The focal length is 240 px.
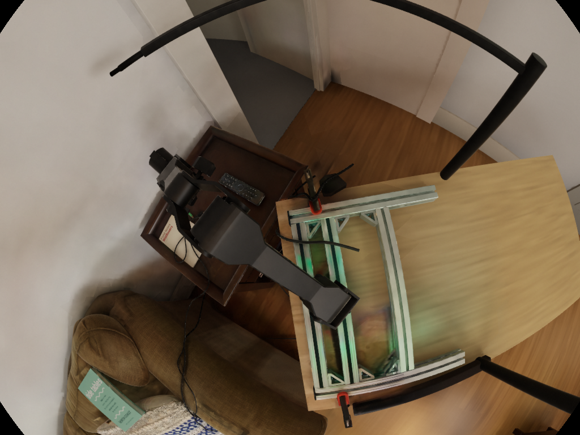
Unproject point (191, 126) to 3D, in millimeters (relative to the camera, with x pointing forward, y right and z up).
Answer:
(808, -379, 351)

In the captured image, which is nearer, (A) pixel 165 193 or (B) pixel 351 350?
(A) pixel 165 193

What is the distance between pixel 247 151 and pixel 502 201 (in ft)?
2.940

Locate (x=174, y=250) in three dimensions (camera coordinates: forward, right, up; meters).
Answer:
(0.742, -0.395, -0.112)

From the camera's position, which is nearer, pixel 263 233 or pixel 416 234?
pixel 416 234

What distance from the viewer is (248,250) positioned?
1.004 feet

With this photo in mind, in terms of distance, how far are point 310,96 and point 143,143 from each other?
135.9 cm

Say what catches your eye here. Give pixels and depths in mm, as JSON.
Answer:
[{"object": "green book", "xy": [116, 406], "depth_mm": 464}, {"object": "black remote control", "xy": [238, 187], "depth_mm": 754}]

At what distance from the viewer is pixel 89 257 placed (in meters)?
0.614

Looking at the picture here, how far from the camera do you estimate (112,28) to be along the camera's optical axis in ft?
1.115

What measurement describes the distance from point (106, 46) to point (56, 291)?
781 millimetres

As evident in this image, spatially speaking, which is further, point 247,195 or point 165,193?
point 247,195

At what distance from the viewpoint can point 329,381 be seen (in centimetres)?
48.6

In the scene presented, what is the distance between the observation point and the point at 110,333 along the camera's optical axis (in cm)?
55.0

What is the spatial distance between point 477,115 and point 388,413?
198.7 cm

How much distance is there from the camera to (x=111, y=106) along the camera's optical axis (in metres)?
0.478

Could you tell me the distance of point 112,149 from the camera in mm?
554

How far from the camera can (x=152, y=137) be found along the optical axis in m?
0.675
